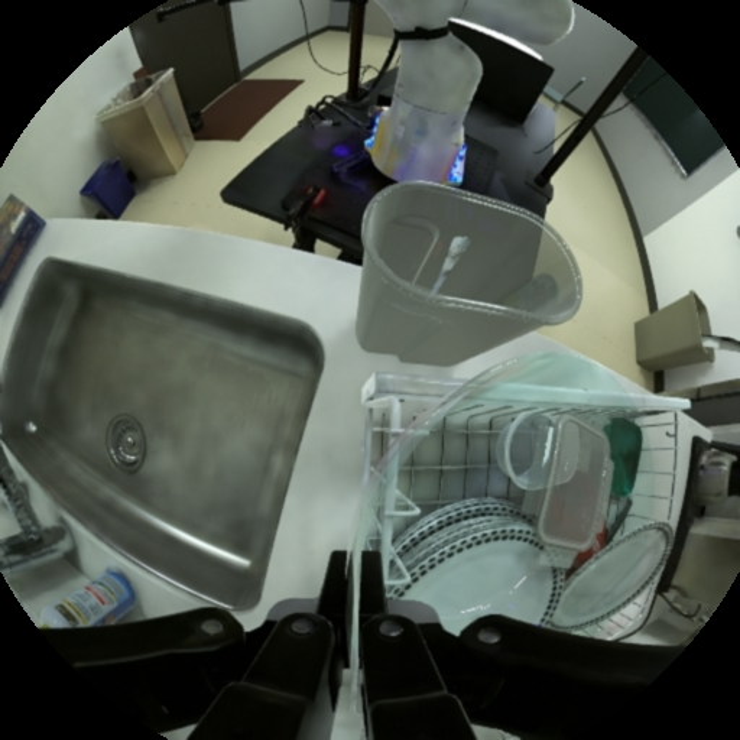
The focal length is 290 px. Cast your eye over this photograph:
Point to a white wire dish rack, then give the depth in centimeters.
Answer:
(392, 383), 21.0 centimeters

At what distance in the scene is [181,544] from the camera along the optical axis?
0.37 m

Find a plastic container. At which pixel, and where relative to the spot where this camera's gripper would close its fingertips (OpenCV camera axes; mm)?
(489,289), offset (134, -157, 207)

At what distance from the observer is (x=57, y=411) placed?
386 mm

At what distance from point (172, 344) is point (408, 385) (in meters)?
0.47

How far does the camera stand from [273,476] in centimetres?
43.9

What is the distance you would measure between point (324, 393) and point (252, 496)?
0.821 ft

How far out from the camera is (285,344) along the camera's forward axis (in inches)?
17.97

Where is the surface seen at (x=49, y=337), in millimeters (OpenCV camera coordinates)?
(-784, -80, 392)

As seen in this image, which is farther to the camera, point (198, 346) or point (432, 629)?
point (198, 346)

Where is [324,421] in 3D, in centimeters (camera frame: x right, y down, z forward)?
(-5.3, 6.0, 33.3)

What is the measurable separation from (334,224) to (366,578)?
46.1 centimetres

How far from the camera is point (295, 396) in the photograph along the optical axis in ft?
1.54

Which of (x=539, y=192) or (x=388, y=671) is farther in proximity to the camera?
(x=539, y=192)

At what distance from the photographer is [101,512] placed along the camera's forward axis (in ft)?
1.04

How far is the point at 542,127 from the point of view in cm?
62.0

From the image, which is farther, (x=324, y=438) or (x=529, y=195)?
(x=529, y=195)

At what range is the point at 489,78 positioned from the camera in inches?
19.37

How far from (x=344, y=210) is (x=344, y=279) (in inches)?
6.16
